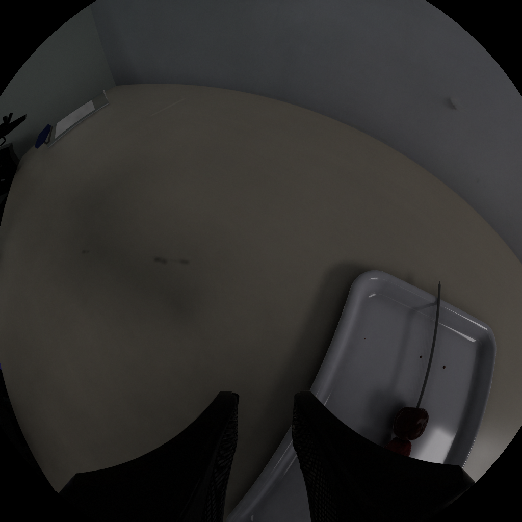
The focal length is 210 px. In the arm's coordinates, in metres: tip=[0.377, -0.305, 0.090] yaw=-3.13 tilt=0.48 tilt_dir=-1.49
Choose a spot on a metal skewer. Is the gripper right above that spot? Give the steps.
Metal skewer: pixel (438, 312)
Spot straight below the gripper: (266, 390)
Offset right in the image ≈ 0.144 m
Offset up in the image ≈ 0.044 m
Image right, in the arm's axes = (cos(yaw), sin(yaw)) = (cos(-3.13), sin(-3.13)) = (-1.000, -0.012)
Image up, in the arm's axes = (-sin(yaw), cos(yaw)) = (0.012, -1.000)
Move = offset right × image right + offset up × image up = 0.144 × (-1.000, -0.012) + 0.044 × (0.012, -1.000) = (-0.143, -0.046) m
Goal = tip + move = (0.377, -0.305) + (-0.143, -0.046) = (0.234, -0.351) m
Distance to move = √((-0.143)² + (-0.046)²) = 0.150 m
Lined up (within 0.02 m)? 0.150 ≥ 0.02, so no
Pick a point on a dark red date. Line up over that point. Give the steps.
Dark red date: pixel (411, 427)
Spot straight below the gripper: (266, 390)
Offset right in the image ≈ 0.101 m
Offset up in the image ≈ -0.039 m
Image right, in the arm's axes = (cos(yaw), sin(yaw)) = (cos(-3.13), sin(-3.13)) = (-1.000, -0.012)
Image up, in the arm's axes = (-sin(yaw), cos(yaw)) = (0.012, -1.000)
Move = offset right × image right + offset up × image up = 0.101 × (-1.000, -0.012) + (-0.039) × (0.012, -1.000) = (-0.101, 0.038) m
Goal = tip + move = (0.377, -0.305) + (-0.101, 0.038) = (0.276, -0.267) m
Distance to move = √((-0.101)² + 0.038²) = 0.108 m
Lined up to begin with (within 0.02 m)? 0.108 ≥ 0.02, so no
